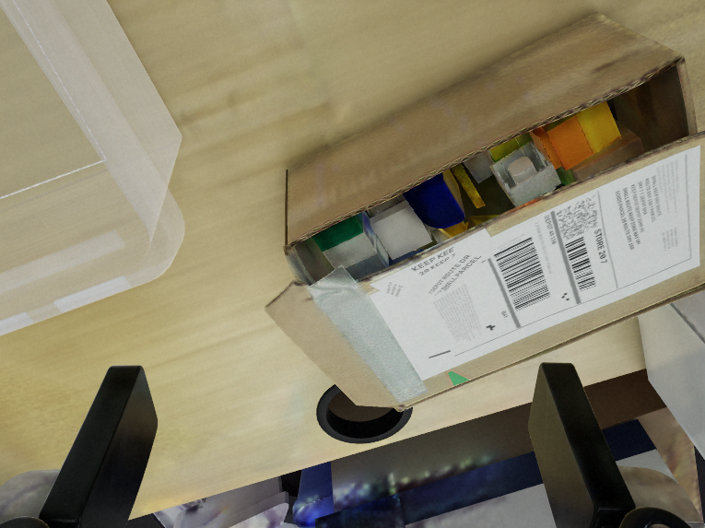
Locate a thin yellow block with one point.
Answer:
[474, 197]

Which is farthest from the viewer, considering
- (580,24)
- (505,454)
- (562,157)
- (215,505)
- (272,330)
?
(215,505)

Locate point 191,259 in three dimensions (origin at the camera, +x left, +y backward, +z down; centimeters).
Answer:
(12.7, -46.1, -0.4)

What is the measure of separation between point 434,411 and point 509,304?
0.255m

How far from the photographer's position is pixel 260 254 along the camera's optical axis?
18.26 inches

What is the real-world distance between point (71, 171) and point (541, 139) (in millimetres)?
316

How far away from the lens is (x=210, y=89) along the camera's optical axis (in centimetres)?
39.1

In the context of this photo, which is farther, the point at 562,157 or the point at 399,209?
the point at 399,209

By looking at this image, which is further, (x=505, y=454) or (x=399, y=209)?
(x=505, y=454)

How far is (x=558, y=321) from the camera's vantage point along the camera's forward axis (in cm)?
37.7

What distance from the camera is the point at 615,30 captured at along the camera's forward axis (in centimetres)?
35.1

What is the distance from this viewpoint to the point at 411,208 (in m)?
0.390

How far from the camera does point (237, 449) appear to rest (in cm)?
58.5

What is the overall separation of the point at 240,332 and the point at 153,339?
7.4cm

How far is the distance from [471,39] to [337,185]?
5.30 inches

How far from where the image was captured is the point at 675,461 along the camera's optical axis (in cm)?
88.0

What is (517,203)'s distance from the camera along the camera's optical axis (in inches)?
14.78

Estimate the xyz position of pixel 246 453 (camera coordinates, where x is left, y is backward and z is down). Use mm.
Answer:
(107, -590, 191)
